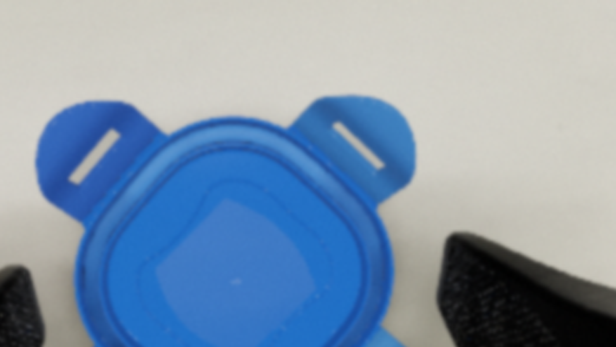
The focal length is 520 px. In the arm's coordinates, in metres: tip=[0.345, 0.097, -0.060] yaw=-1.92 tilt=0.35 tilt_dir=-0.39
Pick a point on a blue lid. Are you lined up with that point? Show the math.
Blue lid: pixel (284, 265)
Going straight down, the gripper lands at: (236, 270)
Offset right in the picture: about 0.014 m
Offset up in the picture: about 0.001 m
Picture right, in the arm's axes = (cos(yaw), sin(yaw)) = (cos(-1.92), sin(-1.92)) = (-0.342, -0.940)
Picture up, in the arm's axes = (-sin(yaw), cos(yaw)) = (0.940, -0.342)
Move = offset right * picture right + offset up * picture up = 0.014 * (-0.342, -0.940) + 0.001 * (0.940, -0.342) = (-0.004, -0.014) m
Goal = tip + move = (0.345, 0.097) + (-0.004, -0.014) = (0.341, 0.083) m
Length of the move = sqrt((-0.004)^2 + (-0.014)^2) = 0.015 m
Lined up (within 0.02 m)? 0.015 < 0.02, so yes
